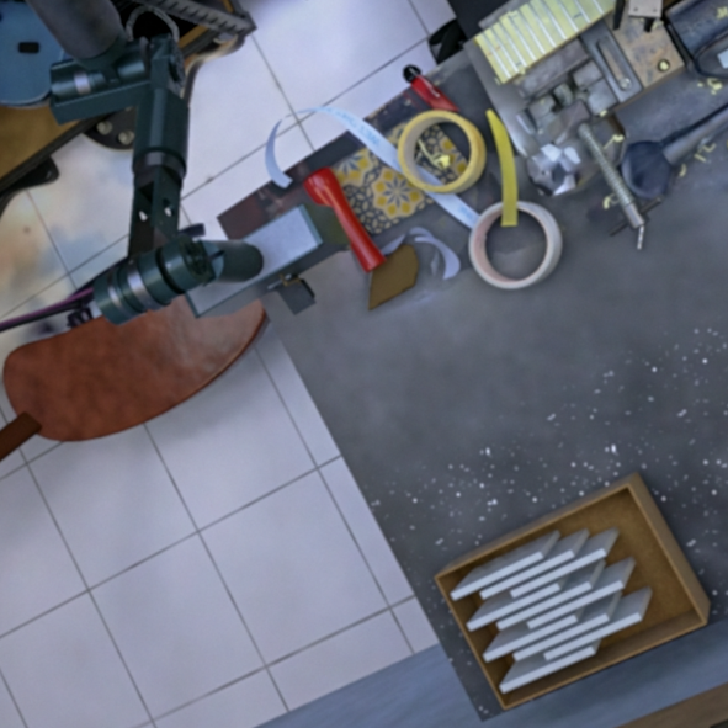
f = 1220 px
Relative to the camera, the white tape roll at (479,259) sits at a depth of 1.3 metres.
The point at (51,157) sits 2.5 metres from the camera.
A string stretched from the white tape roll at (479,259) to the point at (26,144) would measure 1.3 metres.
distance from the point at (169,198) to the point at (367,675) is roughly 1.5 metres
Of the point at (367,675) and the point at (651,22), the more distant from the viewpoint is the point at (367,675).
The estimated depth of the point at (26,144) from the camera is 2.4 metres.
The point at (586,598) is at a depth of 1.3 metres.
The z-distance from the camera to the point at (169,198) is 1.1 metres.
